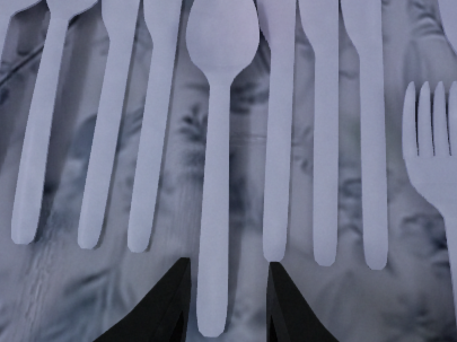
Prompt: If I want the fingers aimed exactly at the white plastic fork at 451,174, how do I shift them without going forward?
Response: Right: 3.5 in, up: 0.2 in.

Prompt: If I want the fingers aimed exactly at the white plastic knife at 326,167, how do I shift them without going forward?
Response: Right: 1.5 in, up: 0.3 in.

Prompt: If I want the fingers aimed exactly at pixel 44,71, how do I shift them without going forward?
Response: Left: 3.2 in, up: 1.6 in.

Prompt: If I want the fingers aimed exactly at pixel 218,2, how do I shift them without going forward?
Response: Left: 0.4 in, up: 2.5 in.

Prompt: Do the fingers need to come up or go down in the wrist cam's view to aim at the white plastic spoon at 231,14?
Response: Up.

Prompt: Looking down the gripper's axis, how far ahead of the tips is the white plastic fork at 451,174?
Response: Approximately 2.1 in.

